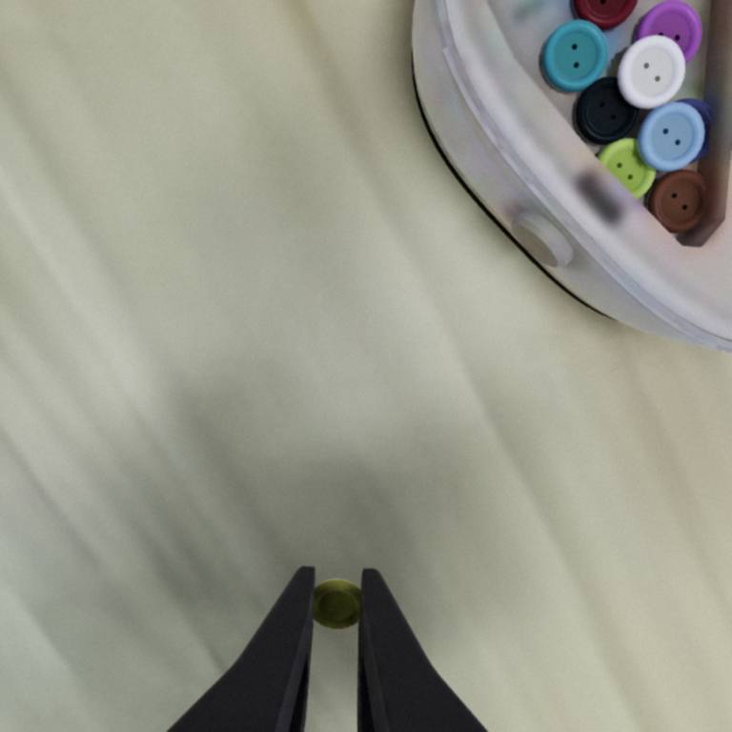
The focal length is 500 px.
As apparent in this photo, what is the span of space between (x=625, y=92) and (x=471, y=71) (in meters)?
0.028

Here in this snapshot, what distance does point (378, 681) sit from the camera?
64 millimetres

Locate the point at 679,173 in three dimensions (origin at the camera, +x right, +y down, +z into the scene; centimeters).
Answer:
(5.7, -3.5, 9.2)

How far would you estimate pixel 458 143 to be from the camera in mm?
99

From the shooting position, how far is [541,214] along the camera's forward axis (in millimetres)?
91

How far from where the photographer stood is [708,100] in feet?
0.297

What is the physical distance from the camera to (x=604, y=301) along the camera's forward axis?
105mm

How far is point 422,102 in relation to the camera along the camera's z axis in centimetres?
10.9

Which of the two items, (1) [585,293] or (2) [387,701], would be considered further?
(1) [585,293]

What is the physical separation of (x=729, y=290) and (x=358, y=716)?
0.331 ft

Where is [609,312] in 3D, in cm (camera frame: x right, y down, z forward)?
(5.4, -1.2, 11.2)

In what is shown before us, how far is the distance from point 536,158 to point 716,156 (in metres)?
0.034

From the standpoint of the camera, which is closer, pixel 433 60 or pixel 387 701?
pixel 387 701

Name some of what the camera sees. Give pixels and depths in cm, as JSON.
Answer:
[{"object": "teal button", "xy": [587, 49], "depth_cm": 8.8}, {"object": "light blue button", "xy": [678, 143], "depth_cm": 8.9}, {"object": "white button", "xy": [643, 70], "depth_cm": 8.6}, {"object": "black button", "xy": [602, 96], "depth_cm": 9.0}]

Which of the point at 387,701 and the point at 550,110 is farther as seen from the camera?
the point at 550,110

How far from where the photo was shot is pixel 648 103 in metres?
0.087

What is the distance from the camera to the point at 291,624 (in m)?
0.075
